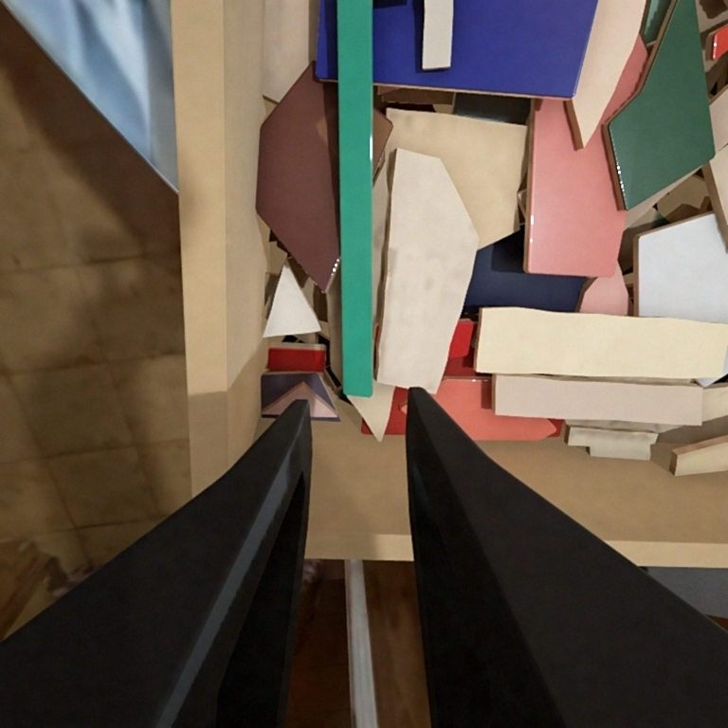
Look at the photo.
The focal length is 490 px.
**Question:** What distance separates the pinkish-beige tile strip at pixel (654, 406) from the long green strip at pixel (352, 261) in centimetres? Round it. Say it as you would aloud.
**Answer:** Twelve centimetres.

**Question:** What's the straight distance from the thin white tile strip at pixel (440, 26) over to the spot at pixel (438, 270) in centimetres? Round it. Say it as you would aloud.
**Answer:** Six centimetres.

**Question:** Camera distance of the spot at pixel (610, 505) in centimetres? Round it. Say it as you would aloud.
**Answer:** Fifteen centimetres.

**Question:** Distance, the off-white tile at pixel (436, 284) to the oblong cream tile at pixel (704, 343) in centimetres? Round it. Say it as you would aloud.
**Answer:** Nine centimetres.

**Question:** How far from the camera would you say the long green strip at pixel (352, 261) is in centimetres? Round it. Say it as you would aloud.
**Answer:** Thirteen centimetres.

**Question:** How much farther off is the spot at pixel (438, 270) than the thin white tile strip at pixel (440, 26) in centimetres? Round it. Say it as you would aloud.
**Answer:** Three centimetres.

